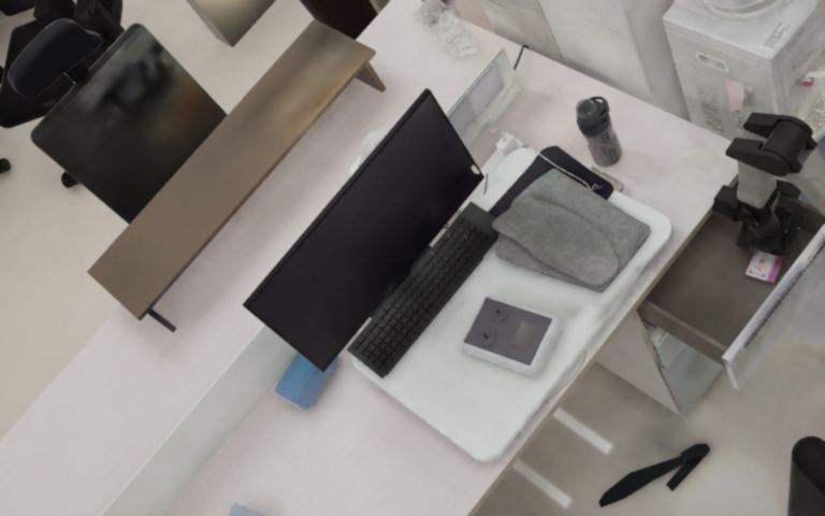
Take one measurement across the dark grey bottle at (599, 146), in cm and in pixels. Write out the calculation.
Physical size: about 7.0 cm
Edges: (589, 151), (618, 139)
Apparent size = sqrt((618 - 589)^2 + (151 - 139)^2) = 31 px
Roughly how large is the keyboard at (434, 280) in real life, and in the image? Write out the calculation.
Physical size: about 43.9 cm
Edges: (365, 364), (490, 214)
Apparent size = sqrt((490 - 365)^2 + (364 - 214)^2) = 195 px
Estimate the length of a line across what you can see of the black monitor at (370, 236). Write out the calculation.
Physical size: about 55.7 cm
Edges: (283, 339), (457, 134)
Apparent size = sqrt((457 - 283)^2 + (339 - 134)^2) = 269 px
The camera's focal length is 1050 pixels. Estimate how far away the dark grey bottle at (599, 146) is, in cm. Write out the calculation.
Distance from the camera = focal length * physical size / apparent size = 1050 * 7.0 / 31 = 237.1 cm
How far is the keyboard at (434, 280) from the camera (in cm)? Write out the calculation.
Distance from the camera = focal length * physical size / apparent size = 1050 * 43.9 / 195 = 236.4 cm
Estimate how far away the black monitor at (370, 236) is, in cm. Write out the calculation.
Distance from the camera = focal length * physical size / apparent size = 1050 * 55.7 / 269 = 217.4 cm
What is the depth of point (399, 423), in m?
2.287
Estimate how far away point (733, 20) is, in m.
2.205
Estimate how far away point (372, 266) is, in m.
2.201
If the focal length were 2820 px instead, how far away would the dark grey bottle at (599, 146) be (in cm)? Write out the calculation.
Distance from the camera = focal length * physical size / apparent size = 2820 * 7.0 / 31 = 636.8 cm
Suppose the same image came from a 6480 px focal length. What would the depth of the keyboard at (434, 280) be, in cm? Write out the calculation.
Distance from the camera = focal length * physical size / apparent size = 6480 * 43.9 / 195 = 1458.8 cm
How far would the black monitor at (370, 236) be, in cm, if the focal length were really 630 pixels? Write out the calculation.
Distance from the camera = focal length * physical size / apparent size = 630 * 55.7 / 269 = 130.4 cm
